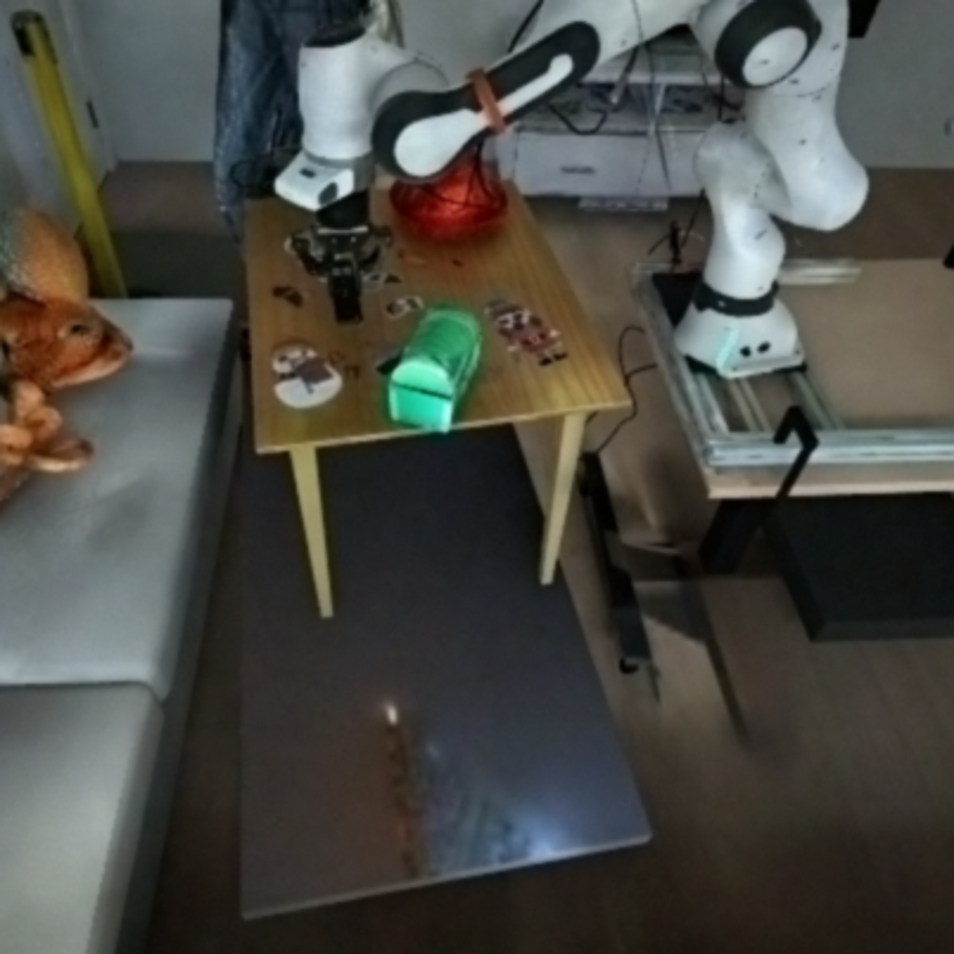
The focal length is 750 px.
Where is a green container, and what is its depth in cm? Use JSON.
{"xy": [430, 369], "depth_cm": 89.9}
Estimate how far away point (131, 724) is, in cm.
121.4
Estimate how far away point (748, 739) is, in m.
1.642
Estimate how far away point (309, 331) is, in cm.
109.6
